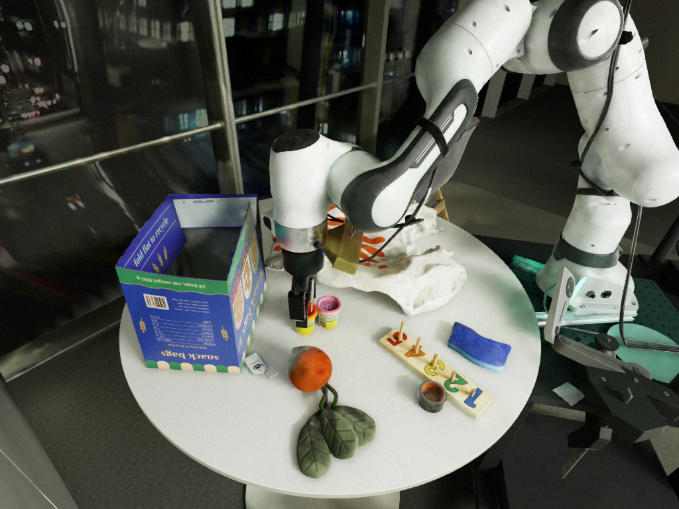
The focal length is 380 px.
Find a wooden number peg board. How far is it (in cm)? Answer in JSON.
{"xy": [395, 341], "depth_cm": 75.4}
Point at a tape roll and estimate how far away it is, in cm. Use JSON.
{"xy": [424, 387], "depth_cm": 66.8}
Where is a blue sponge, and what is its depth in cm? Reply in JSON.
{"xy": [469, 339], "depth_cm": 75.9}
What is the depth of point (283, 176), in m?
0.548
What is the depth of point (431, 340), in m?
0.777
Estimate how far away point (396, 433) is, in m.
0.617
